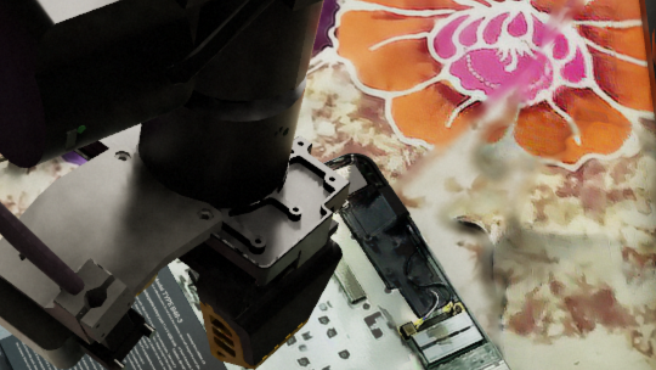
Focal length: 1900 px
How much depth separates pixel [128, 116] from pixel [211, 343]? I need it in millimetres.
145
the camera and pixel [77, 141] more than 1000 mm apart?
No.
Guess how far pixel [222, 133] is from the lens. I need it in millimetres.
672
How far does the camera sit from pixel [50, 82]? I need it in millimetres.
590
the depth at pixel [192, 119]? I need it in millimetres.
670
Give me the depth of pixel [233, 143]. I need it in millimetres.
675
